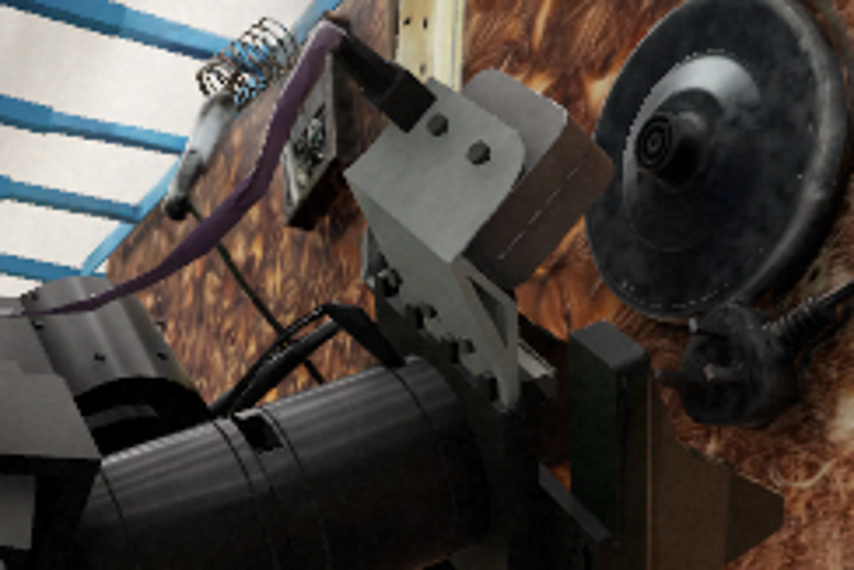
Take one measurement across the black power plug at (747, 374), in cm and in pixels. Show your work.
True span: about 4.8 cm
Edge pixels: (742, 301), (751, 425)
Apparent span = sqrt((751 - 742)^2 + (425 - 301)^2) = 124 px
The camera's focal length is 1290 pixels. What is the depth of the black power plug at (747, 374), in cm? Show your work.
Distance = focal length * true span / apparent span = 1290 * 4.8 / 124 = 49.9 cm
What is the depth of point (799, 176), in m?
0.490
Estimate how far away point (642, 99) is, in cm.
58.5
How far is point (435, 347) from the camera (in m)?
0.349
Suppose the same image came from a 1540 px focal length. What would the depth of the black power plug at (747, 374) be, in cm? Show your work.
Distance = focal length * true span / apparent span = 1540 * 4.8 / 124 = 59.6 cm
